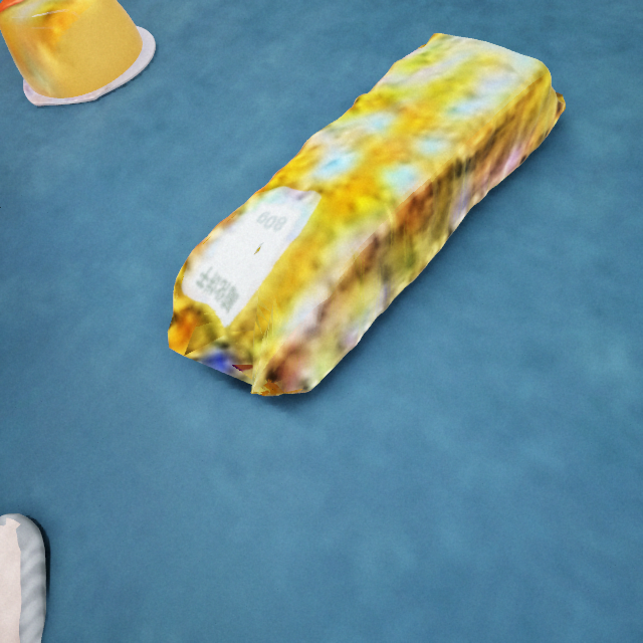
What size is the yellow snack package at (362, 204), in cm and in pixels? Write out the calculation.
True span ≈ 15.6 cm
Endpoints: (208, 366), (511, 50)
Apparent span = √((511 − 208)² + (366 − 50)²) = 438 px
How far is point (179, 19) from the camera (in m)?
0.286
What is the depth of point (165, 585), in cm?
12.6
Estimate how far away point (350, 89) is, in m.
0.221
